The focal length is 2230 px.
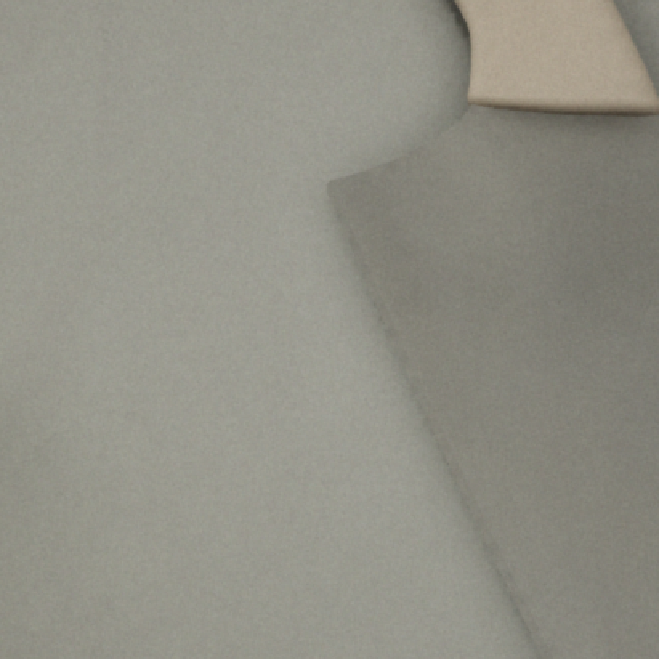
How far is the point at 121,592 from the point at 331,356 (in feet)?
0.148

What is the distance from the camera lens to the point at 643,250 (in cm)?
31.1

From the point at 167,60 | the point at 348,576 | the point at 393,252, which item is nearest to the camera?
the point at 348,576

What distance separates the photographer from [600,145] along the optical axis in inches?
12.62

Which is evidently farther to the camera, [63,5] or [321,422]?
[63,5]

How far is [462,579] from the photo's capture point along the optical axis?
11.65 inches

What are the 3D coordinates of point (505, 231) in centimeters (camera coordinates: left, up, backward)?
(-2.5, 1.4, -31.7)

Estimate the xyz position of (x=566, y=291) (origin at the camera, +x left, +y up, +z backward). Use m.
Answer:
(-0.033, 0.005, -0.311)

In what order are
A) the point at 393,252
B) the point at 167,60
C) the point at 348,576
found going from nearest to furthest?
1. the point at 348,576
2. the point at 393,252
3. the point at 167,60

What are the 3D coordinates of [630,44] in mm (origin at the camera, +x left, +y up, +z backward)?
(-44, 41, -324)

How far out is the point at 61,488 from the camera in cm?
30.8

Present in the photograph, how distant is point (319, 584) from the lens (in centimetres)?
29.7

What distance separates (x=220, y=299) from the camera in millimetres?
321

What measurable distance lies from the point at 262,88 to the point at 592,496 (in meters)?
0.085

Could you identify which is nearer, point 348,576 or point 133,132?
point 348,576

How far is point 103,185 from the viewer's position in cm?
33.3

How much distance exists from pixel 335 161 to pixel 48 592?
78 mm

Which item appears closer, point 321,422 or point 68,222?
point 321,422

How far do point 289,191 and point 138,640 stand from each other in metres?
0.073

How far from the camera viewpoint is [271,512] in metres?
0.303

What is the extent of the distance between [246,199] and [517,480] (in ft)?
0.204

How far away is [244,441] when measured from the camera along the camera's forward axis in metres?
0.309

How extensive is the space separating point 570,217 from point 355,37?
0.049 meters
